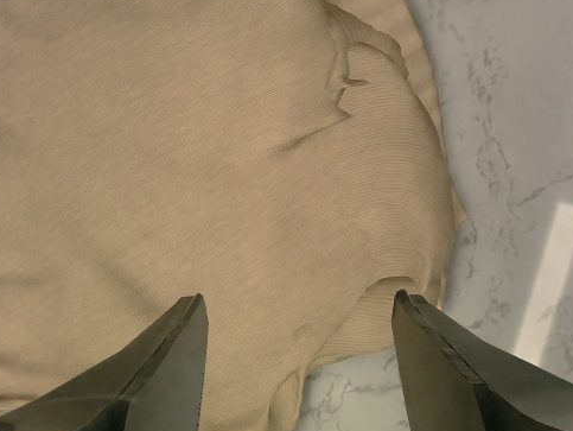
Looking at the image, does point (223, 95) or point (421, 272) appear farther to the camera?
point (223, 95)

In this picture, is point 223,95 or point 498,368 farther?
point 223,95

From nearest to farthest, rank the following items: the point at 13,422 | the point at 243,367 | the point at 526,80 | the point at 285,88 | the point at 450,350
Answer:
1. the point at 13,422
2. the point at 450,350
3. the point at 526,80
4. the point at 285,88
5. the point at 243,367

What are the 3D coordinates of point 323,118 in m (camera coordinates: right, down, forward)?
(0.015, -0.039, 0.255)

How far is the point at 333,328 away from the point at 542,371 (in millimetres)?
174

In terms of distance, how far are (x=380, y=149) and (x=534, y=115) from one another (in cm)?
5.8

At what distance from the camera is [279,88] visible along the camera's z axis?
260mm

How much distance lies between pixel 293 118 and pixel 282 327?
8.8 centimetres

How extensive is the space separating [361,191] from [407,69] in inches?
1.99

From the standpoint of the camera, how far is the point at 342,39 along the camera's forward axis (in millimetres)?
249

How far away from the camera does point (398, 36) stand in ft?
0.800

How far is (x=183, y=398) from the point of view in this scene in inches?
4.83

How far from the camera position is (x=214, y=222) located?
0.909ft

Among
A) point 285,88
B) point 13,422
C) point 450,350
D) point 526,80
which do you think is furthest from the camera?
point 285,88

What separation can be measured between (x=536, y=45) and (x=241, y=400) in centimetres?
18.9

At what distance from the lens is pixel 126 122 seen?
28.5 cm

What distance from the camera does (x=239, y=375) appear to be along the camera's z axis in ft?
0.926

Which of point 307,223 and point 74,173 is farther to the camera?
point 74,173

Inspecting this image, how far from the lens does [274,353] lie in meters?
0.274

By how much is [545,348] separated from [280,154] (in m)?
0.128

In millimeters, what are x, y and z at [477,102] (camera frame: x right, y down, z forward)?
(72, -43, 240)

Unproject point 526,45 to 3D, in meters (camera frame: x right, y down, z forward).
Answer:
(0.088, -0.062, 0.232)

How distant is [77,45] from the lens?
0.943ft
